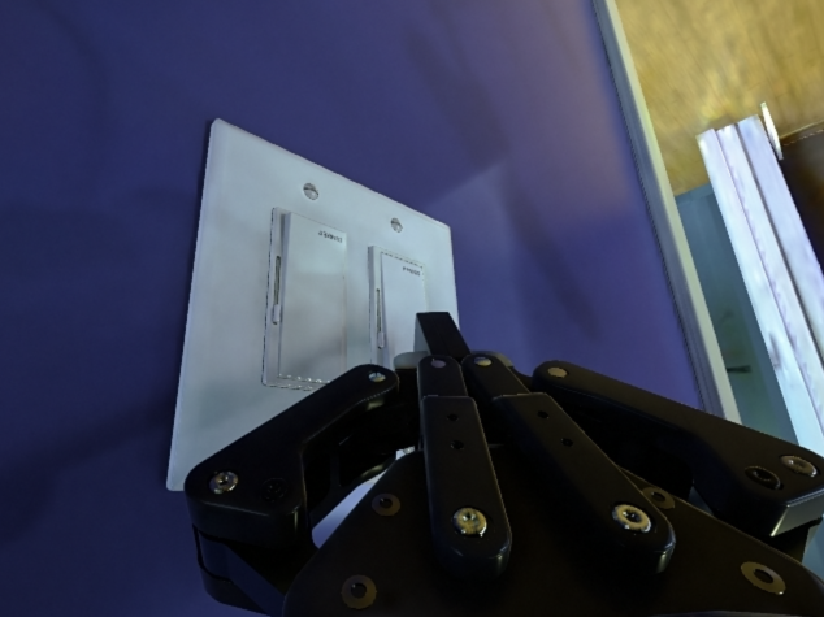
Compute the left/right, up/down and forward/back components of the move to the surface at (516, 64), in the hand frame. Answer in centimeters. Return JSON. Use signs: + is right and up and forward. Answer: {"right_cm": 11.1, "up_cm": 11.8, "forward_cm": 26.8}
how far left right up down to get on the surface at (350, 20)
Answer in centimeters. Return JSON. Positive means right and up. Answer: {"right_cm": -2.8, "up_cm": 12.4}
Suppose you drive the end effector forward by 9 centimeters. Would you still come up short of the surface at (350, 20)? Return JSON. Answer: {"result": true}
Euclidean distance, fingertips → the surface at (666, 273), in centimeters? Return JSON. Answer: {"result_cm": 42.6}
